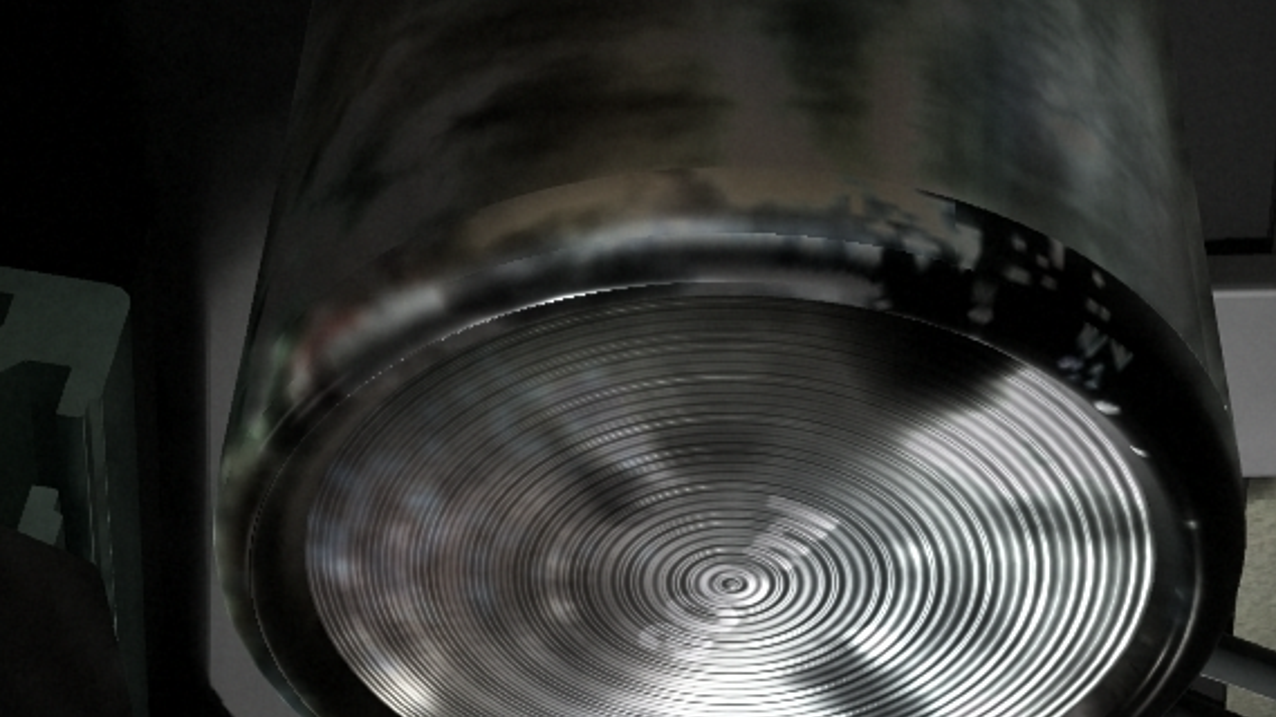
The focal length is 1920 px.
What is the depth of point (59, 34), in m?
0.167
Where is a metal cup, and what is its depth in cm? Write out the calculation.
Position in the image: (877, 272)
Edge pixels: (231, 408), (1231, 408)
Span in the image = 1231 - 231 = 1000 px
True span ≈ 5.0 cm
Depth = focal length * true span / span in the image = 1920 * 5.0 / 1000 = 9.6 cm
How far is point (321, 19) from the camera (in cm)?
11.8
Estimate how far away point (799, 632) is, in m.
0.114
